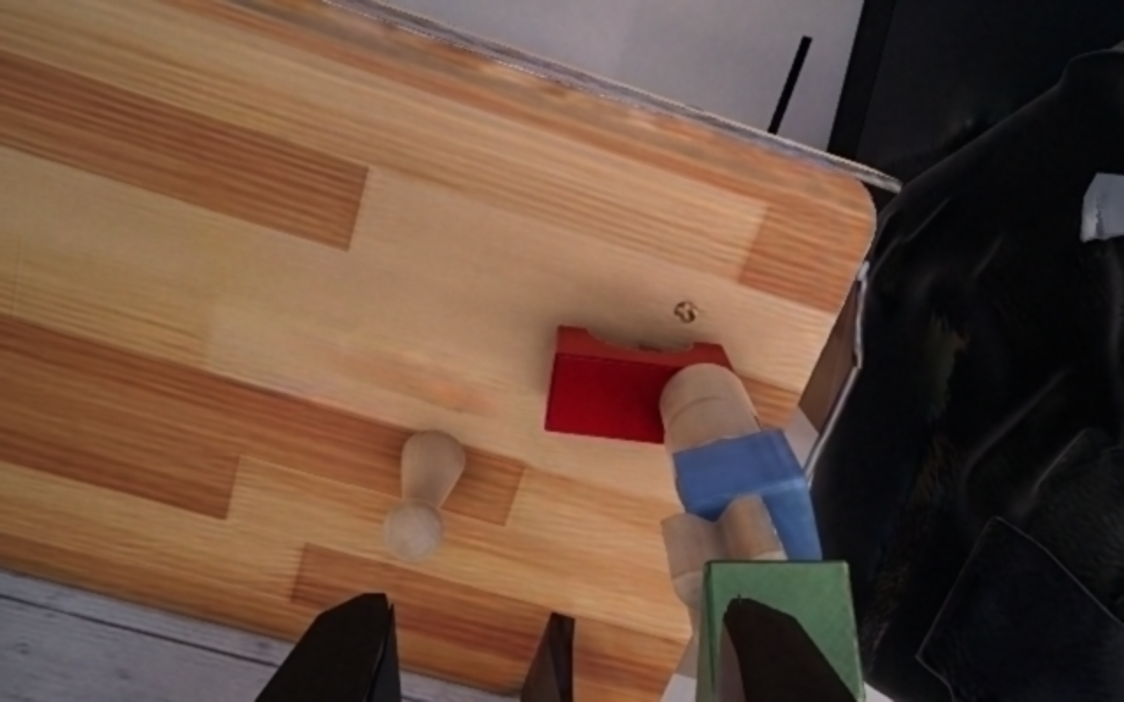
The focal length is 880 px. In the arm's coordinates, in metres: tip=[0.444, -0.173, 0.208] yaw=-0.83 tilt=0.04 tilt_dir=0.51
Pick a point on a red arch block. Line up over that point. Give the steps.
Red arch block: at (619, 381)
Where the gripper would land: (556, 311)
Error right in the picture ≈ 0.021 m
Error up in the picture ≈ -0.014 m
Picture right, in the arm's axes = (cos(yaw), sin(yaw)) = (cos(-0.83), sin(-0.83)) = (0.675, -0.738)
Picture up, in the arm's axes = (-sin(yaw), cos(yaw)) = (0.738, 0.675)
Move = error right * picture right + error up * picture up = 0.021 * (0.675, -0.738) + (-0.014) * (0.738, 0.675) = (0.004, -0.025) m
Target = tip + move = (0.444, -0.173) + (0.004, -0.025) = (0.448, -0.198) m
Length of the move = sqrt(0.004^2 + (-0.025)^2) = 0.025 m
Already lined up (within 0.02 m)? 0.025 >= 0.02, so no
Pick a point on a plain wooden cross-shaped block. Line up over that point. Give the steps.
Plain wooden cross-shaped block: at (745, 534)
Where the gripper would land: (556, 311)
Error right in the picture ≈ 0.041 m
Error up in the picture ≈ -0.008 m
Picture right, in the arm's axes = (cos(yaw), sin(yaw)) = (cos(-0.83), sin(-0.83)) = (0.675, -0.738)
Picture up, in the arm's axes = (-sin(yaw), cos(yaw)) = (0.738, 0.675)
Move = error right * picture right + error up * picture up = 0.041 * (0.675, -0.738) + (-0.008) * (0.738, 0.675) = (0.022, -0.036) m
Target = tip + move = (0.444, -0.173) + (0.022, -0.036) = (0.466, -0.209) m
Length of the move = sqrt(0.022^2 + (-0.036)^2) = 0.042 m
Already lined up (within 0.02 m)? 0.042 >= 0.02, so no
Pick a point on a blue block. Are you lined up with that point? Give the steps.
Blue block: at (761, 467)
Where the gripper would land: (556, 311)
Error right in the picture ≈ 0.051 m
Error up in the picture ≈ -0.006 m
Picture right, in the arm's axes = (cos(yaw), sin(yaw)) = (cos(-0.83), sin(-0.83)) = (0.675, -0.738)
Picture up, in the arm's axes = (-sin(yaw), cos(yaw)) = (0.738, 0.675)
Move = error right * picture right + error up * picture up = 0.051 * (0.675, -0.738) + (-0.006) * (0.738, 0.675) = (0.030, -0.042) m
Target = tip + move = (0.444, -0.173) + (0.030, -0.042) = (0.474, -0.215) m
Length of the move = sqrt(0.030^2 + (-0.042)^2) = 0.052 m
Lined up (within 0.02 m)? 0.052 >= 0.02, so no
